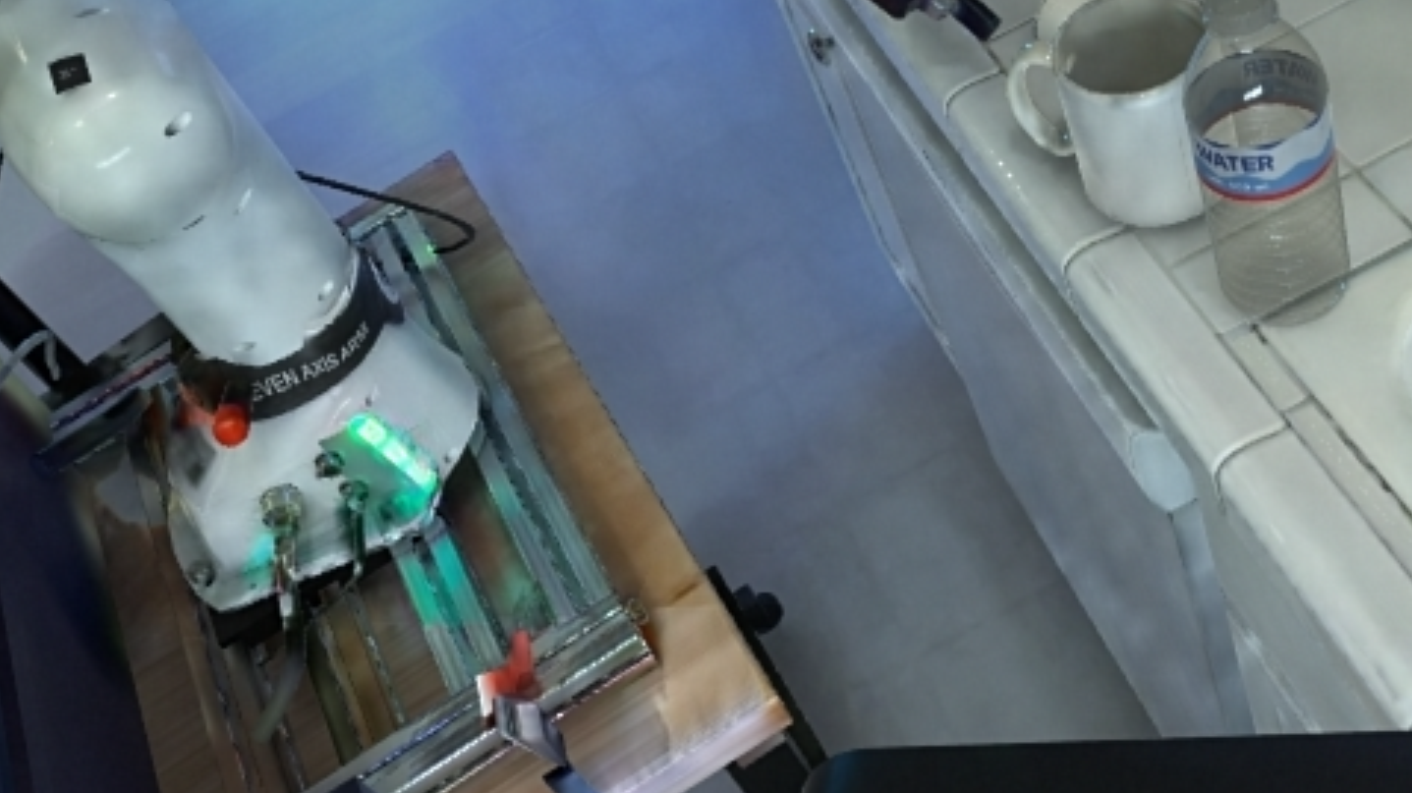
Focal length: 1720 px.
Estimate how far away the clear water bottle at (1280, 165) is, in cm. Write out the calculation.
Real size ~ 6.2 cm
Endpoints: (1197, 179), (1337, 157)
Size in the image = sqrt((1337 - 1197)**2 + (179 - 157)**2) = 142 px
Depth = focal length * real size / size in the image = 1720 * 6.2 / 142 = 75.1 cm
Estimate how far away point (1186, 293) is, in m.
0.89
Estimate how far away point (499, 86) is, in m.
2.75
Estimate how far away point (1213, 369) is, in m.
0.85
